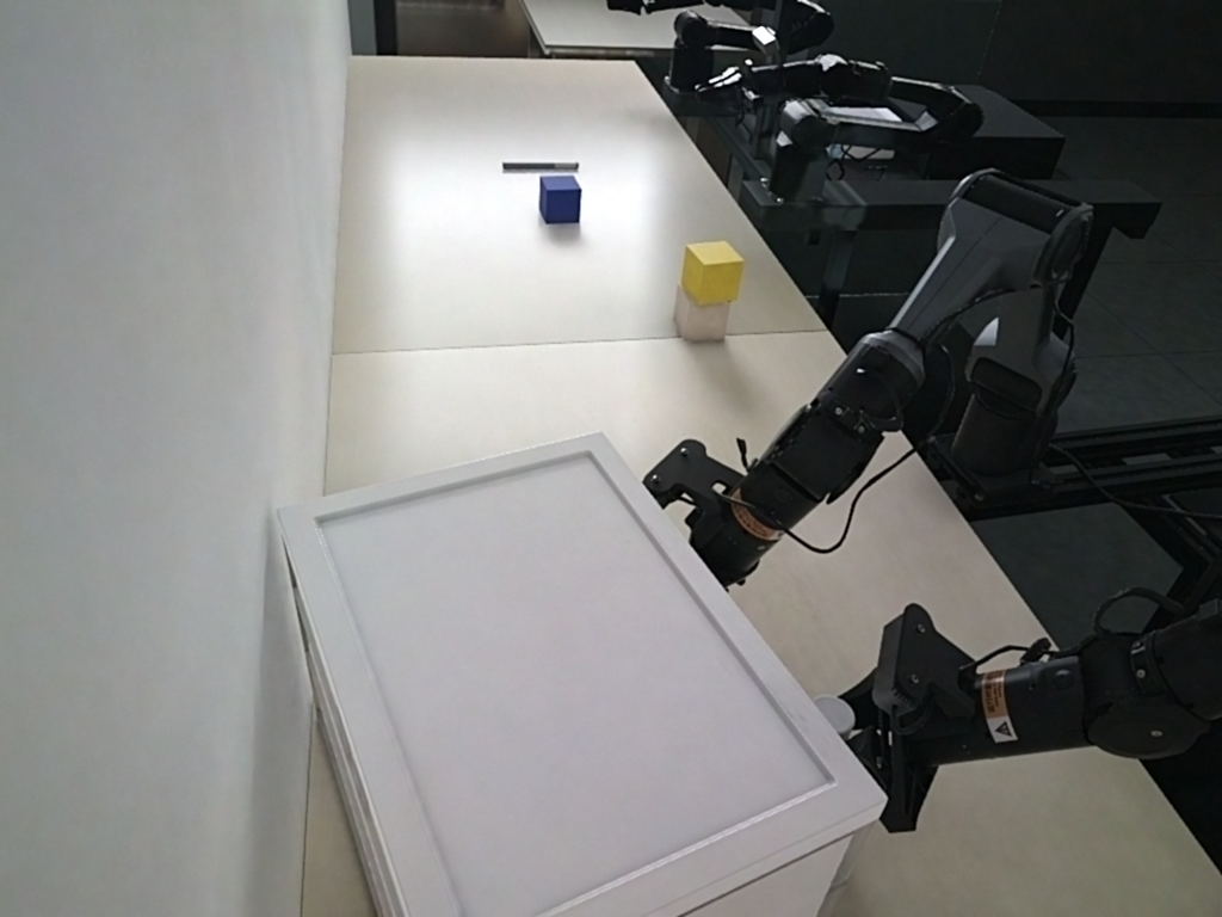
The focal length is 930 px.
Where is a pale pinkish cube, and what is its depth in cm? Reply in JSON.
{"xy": [715, 326], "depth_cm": 129.0}
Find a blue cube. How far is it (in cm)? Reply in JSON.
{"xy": [565, 201], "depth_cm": 153.7}
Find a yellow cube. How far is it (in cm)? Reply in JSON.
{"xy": [723, 264], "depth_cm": 122.8}
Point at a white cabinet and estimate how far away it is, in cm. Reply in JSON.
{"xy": [557, 659], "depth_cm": 55.1}
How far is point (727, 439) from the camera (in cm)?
112.3
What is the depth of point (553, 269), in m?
1.431
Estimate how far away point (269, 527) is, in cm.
62.3
